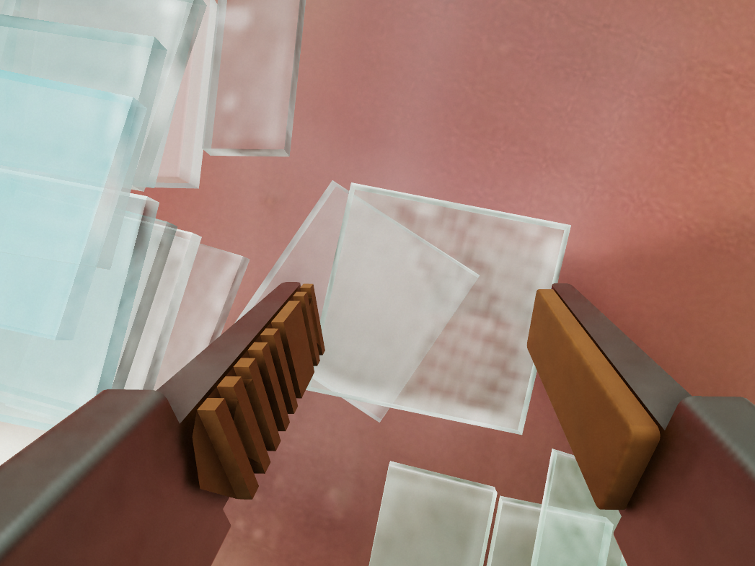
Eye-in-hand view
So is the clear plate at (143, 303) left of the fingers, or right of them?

Left

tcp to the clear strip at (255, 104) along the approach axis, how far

50 millimetres

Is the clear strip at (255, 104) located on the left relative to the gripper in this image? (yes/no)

Yes

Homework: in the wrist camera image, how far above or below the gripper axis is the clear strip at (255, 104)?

Up by 41 millimetres

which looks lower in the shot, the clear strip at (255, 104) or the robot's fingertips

The robot's fingertips

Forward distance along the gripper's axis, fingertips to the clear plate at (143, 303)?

14 millimetres

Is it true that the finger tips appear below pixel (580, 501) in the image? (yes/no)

No

